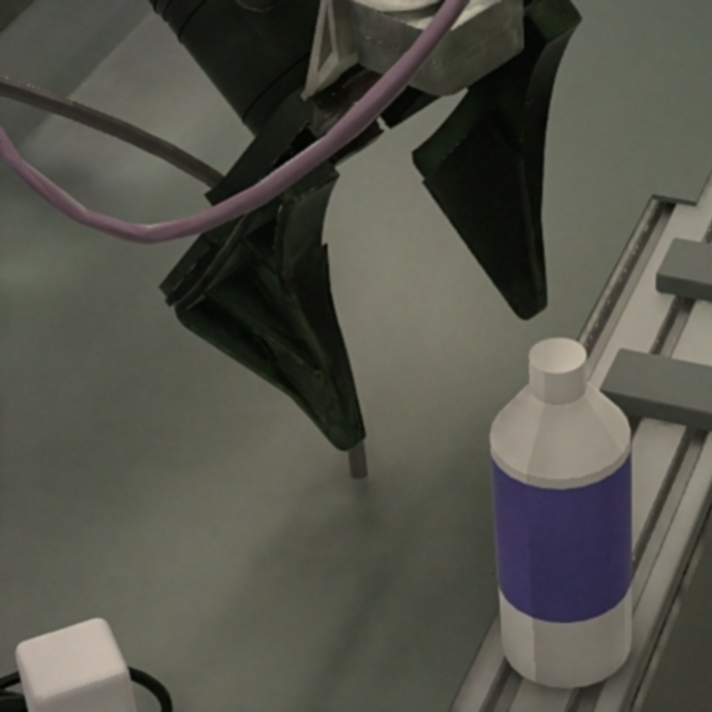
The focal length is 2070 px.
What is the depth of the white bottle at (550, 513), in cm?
74.0
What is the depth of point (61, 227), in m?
1.022
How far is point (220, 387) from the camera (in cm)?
92.0
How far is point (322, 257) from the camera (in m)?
0.682
